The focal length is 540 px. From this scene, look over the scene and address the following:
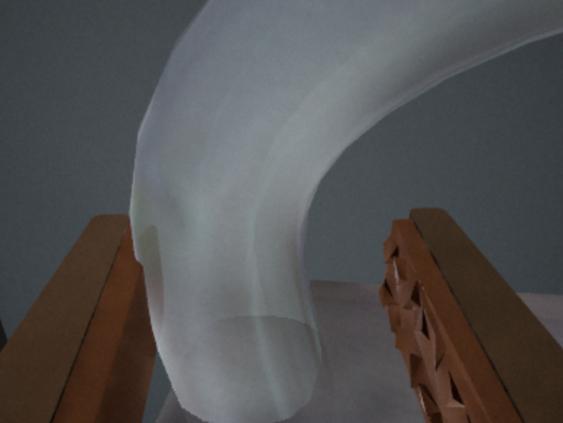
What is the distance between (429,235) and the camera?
0.193 feet

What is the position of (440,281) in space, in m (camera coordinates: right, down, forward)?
(0.015, 0.007, 0.052)

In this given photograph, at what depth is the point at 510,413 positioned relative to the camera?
0.038 metres

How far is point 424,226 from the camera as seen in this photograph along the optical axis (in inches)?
2.38

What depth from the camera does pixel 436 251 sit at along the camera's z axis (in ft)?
0.183

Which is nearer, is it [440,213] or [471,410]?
[471,410]

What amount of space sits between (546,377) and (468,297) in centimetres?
1.0

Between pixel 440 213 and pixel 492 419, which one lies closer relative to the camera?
pixel 492 419

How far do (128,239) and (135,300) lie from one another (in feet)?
0.033

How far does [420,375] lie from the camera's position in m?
0.053

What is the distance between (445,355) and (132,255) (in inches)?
1.25

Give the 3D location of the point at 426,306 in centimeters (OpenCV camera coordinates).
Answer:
(1.4, 0.9, 5.1)

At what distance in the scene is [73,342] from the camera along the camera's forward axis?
0.043 meters

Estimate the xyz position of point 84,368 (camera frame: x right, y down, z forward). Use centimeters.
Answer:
(-1.5, 1.2, 4.1)

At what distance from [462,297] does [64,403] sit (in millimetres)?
34

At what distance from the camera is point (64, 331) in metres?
0.045

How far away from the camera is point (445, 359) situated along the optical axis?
46 mm

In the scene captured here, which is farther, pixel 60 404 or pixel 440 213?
pixel 440 213

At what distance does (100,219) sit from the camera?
0.061 m
